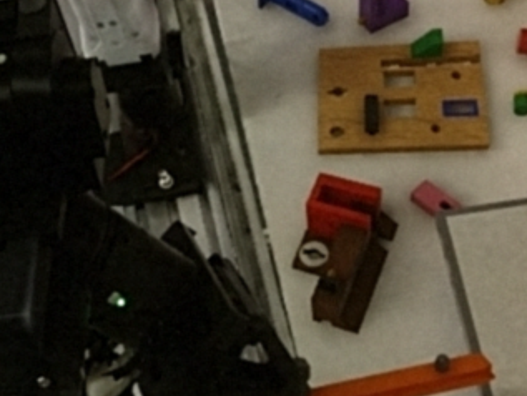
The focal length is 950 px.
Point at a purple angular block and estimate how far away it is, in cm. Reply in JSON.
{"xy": [373, 14], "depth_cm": 93.9}
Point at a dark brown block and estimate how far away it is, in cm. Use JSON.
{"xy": [344, 265], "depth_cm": 79.1}
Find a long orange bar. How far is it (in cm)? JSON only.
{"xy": [429, 373], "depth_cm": 56.4}
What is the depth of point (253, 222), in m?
0.896
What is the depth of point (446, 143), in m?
0.870
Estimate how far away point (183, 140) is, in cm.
90.6
